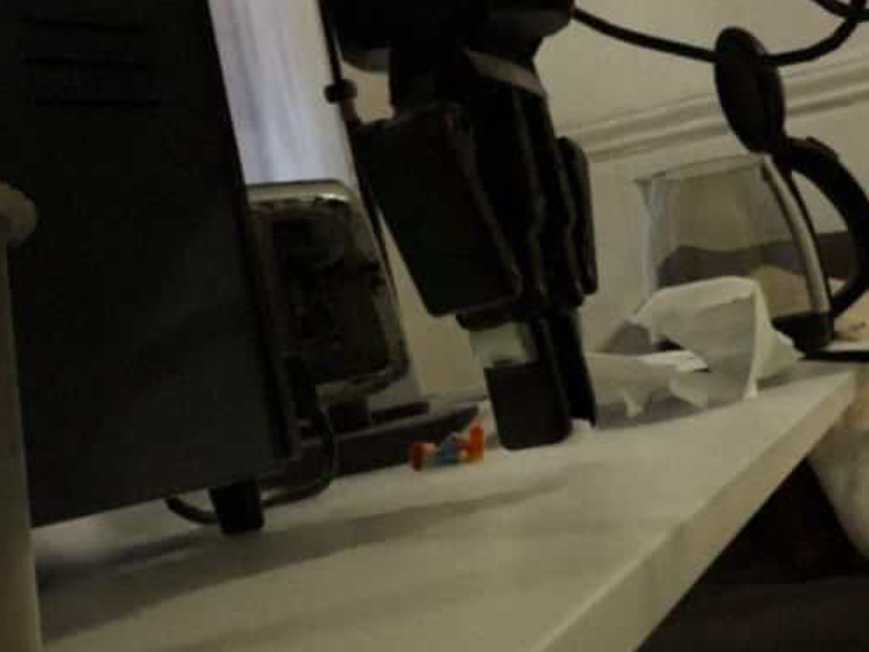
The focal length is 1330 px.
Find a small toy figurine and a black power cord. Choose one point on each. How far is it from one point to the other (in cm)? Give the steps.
Small toy figurine: pixel (445, 451), depth ≈ 60.0 cm
Black power cord: pixel (314, 486), depth ≈ 56.1 cm
Gap across the image ≈ 5.2 cm
Depth gap = 60.0 - 56.1 = 3.9 cm
Straight-line distance = √(gap across the image² + depth gap²) = √(5.2² + 3.9²) = 6.5 cm
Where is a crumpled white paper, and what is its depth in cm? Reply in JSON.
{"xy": [736, 305], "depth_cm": 68.2}
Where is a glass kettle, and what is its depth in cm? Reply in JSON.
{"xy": [682, 235], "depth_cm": 110.4}
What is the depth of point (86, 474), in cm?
41.1
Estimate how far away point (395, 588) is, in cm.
27.1
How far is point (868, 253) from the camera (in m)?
1.18
